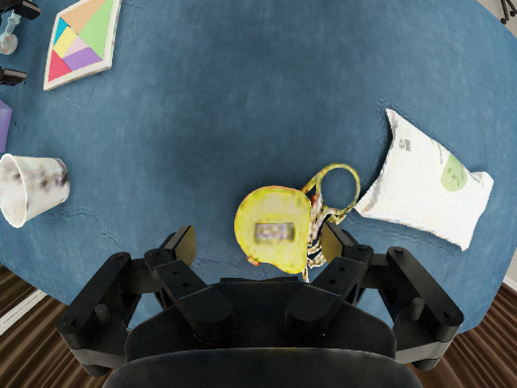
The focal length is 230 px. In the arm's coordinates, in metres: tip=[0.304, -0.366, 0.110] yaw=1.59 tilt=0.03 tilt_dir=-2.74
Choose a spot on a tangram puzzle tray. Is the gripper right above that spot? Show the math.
Tangram puzzle tray: at (57, 82)
Spot straight below the gripper: (258, 216)
Error right in the image ≈ -0.244 m
Error up in the image ≈ 0.160 m
Image right, in the arm's axes = (cos(yaw), sin(yaw)) = (cos(1.59), sin(1.59)) = (-0.019, 1.000)
Image up, in the arm's axes = (-sin(yaw), cos(yaw)) = (-1.000, -0.019)
Move = error right × image right + error up × image up = -0.244 × (-0.019, 1.000) + 0.160 × (-1.000, -0.019) = (-0.155, -0.247) m
Target = tip + move = (0.304, -0.366) + (-0.155, -0.247) = (0.149, -0.613) m
Length of the move = √((-0.155)² + (-0.247)²) = 0.292 m
Lined up (within 0.02 m)? 0.292 ≥ 0.02, so no
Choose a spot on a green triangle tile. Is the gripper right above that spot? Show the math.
Green triangle tile: at (93, 36)
Spot straight below the gripper: (258, 216)
Error right in the image ≈ -0.185 m
Error up in the image ≈ 0.203 m
Image right, in the arm's axes = (cos(yaw), sin(yaw)) = (cos(1.59), sin(1.59)) = (-0.019, 1.000)
Image up, in the arm's axes = (-sin(yaw), cos(yaw)) = (-1.000, -0.019)
Move = error right × image right + error up × image up = -0.185 × (-0.019, 1.000) + 0.203 × (-1.000, -0.019) = (-0.199, -0.189) m
Target = tip + move = (0.304, -0.366) + (-0.199, -0.189) = (0.105, -0.555) m
Length of the move = √((-0.199)² + (-0.189)²) = 0.274 m
Lined up (within 0.02 m)? 0.274 ≥ 0.02, so no
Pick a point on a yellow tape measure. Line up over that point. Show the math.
Yellow tape measure: at (284, 236)
Spot straight below the gripper: (258, 216)
Error right in the image ≈ 0.022 m
Error up in the image ≈ -0.018 m
Image right, in the arm's axes = (cos(yaw), sin(yaw)) = (cos(1.59), sin(1.59)) = (-0.019, 1.000)
Image up, in the arm's axes = (-sin(yaw), cos(yaw)) = (-1.000, -0.019)
Move = error right × image right + error up × image up = 0.022 × (-0.019, 1.000) + (-0.018) × (-1.000, -0.019) = (0.018, 0.022) m
Target = tip + move = (0.304, -0.366) + (0.018, 0.022) = (0.322, -0.344) m
Length of the move = √(0.018² + 0.022²) = 0.028 m
Lined up before moving (within 0.02 m)? 0.028 ≥ 0.02, so no
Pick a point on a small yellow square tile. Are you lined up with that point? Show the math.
Small yellow square tile: at (64, 42)
Spot straight below the gripper: (258, 216)
Error right in the image ≈ -0.240 m
Error up in the image ≈ 0.214 m
Image right, in the arm's axes = (cos(yaw), sin(yaw)) = (cos(1.59), sin(1.59)) = (-0.019, 1.000)
Image up, in the arm's axes = (-sin(yaw), cos(yaw)) = (-1.000, -0.019)
Move = error right × image right + error up × image up = -0.240 × (-0.019, 1.000) + 0.214 × (-1.000, -0.019) = (-0.209, -0.244) m
Target = tip + move = (0.304, -0.366) + (-0.209, -0.244) = (0.095, -0.610) m
Length of the move = √((-0.209)² + (-0.244)²) = 0.321 m
Lined up (within 0.02 m)? 0.321 ≥ 0.02, so no
